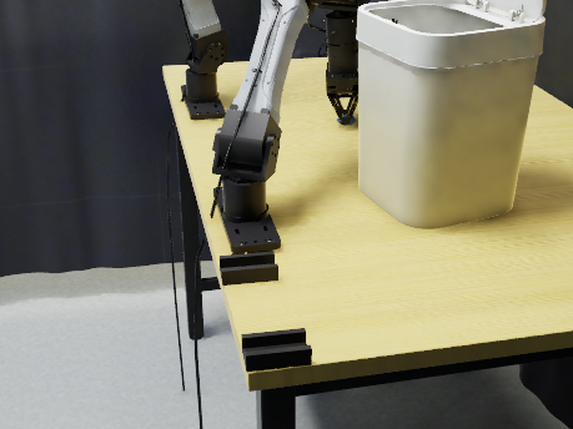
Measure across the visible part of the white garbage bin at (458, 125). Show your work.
True span ≈ 25.3 cm
Edge pixels: (358, 64), (536, 64)
Span in pixels = 536 - 358 = 178 px
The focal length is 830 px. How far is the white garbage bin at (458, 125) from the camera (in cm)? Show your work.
Depth = focal length · true span / span in pixels = 830 · 25.3 / 178 = 118.0 cm
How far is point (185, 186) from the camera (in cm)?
200.8
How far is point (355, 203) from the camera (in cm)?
127.1
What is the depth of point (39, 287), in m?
2.441
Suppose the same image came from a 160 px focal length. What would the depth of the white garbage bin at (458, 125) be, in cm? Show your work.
Depth = focal length · true span / span in pixels = 160 · 25.3 / 178 = 22.7 cm
